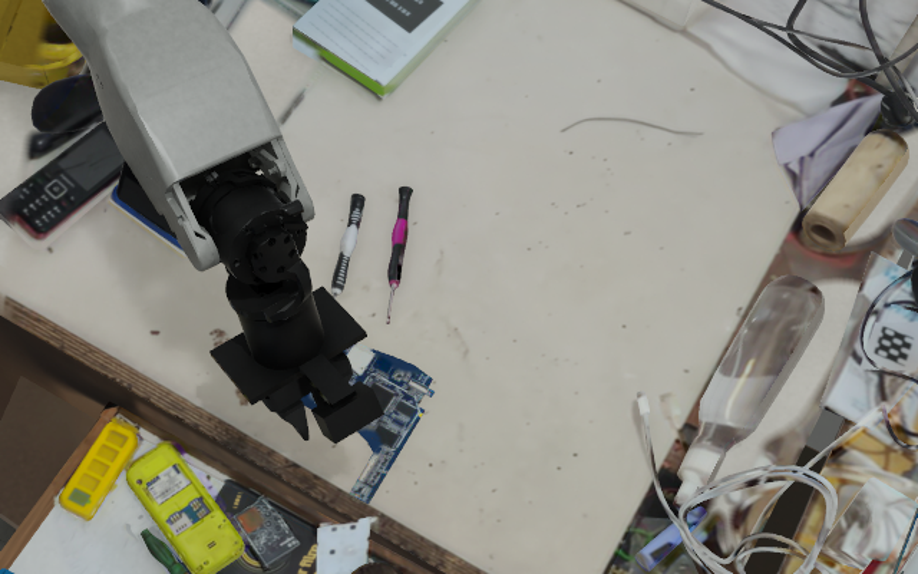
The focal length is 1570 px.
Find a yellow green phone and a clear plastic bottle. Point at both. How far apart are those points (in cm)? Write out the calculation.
Yellow green phone: at (205, 546), depth ≈ 124.7 cm
Clear plastic bottle: at (746, 399), depth ≈ 130.3 cm
Offset across the image ≈ 45.3 cm
Depth offset = 130.3 − 124.7 = 5.6 cm
Total distance = √(offset across the image² + depth offset²) = √(45.3² + 5.6²) = 45.6 cm
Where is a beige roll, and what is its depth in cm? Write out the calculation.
Position in the image: (845, 213)
Edge pixels: (816, 243), (897, 135)
Size in pixels = √((897 − 816)² + (243 − 135)²) = 135 px
Actual size ≈ 12.8 cm
Distance from the camera = focal length × actual size ÷ size in pixels = 1570 × 12.8 ÷ 135 = 148.9 cm
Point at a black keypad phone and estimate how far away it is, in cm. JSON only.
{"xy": [71, 195], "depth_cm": 138.5}
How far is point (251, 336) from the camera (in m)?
1.154
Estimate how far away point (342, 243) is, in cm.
138.7
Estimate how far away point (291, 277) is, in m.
1.101
